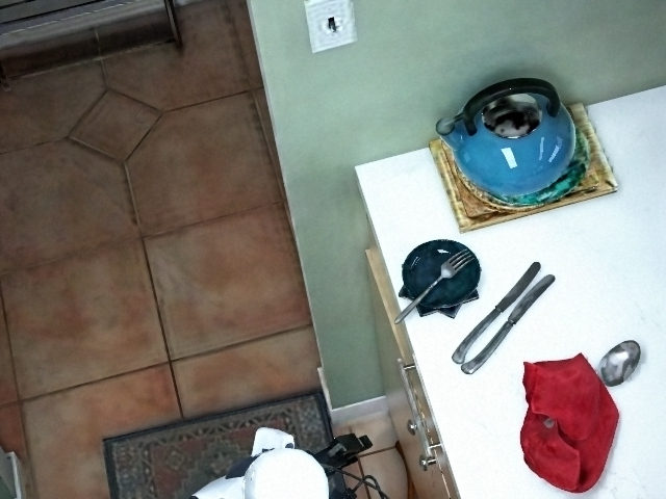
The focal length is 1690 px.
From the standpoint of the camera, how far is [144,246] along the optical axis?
399.7cm

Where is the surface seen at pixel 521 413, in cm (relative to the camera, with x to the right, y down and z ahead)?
(29.7, 25.8, 265.8)

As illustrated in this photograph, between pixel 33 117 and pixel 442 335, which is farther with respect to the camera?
pixel 33 117

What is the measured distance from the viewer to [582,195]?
2.846 meters

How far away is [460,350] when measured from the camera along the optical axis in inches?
107.04

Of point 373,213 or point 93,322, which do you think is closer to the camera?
point 373,213

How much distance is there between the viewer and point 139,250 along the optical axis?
3.994 meters

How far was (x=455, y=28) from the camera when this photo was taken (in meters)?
2.704

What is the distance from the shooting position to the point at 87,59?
4.251 meters

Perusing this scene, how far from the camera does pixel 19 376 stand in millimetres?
3838

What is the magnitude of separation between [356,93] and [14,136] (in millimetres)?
1659

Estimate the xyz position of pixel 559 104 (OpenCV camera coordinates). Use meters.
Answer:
(0.368, -0.236, 2.746)

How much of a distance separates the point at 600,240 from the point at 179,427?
1.267m

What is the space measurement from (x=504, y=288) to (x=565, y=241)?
13.7 centimetres

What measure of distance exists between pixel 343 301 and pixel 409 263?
52.6cm

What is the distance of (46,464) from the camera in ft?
12.179

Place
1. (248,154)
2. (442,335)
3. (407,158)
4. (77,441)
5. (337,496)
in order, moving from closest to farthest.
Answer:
(337,496) < (442,335) < (407,158) < (77,441) < (248,154)

